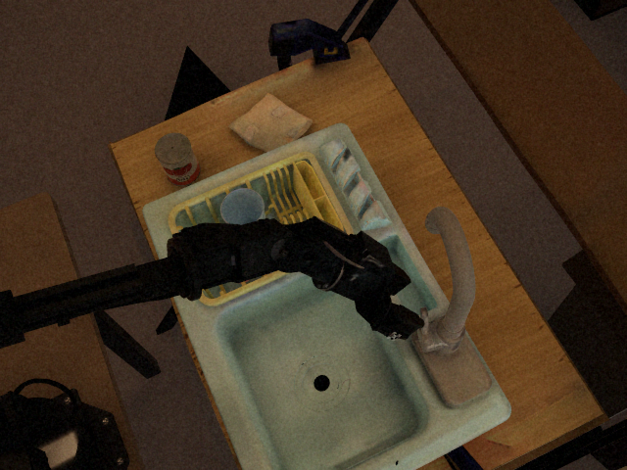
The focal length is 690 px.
Depth reading at the yellow dish rack at <309, 180>?
=> 825 mm
Give me the range from the camera to the container at <184, 173>.
=> 883 mm
I need the actual distance from the point at <63, 245> to the container at <184, 173>, not the on-screen one.
=> 190 mm
Figure out whether the point at <306, 391> or the flat beige square at <273, 117> is nearer the camera.
=> the point at <306, 391>
How far does the point at <563, 75> lie from the point of view of this shot?
=> 847 mm
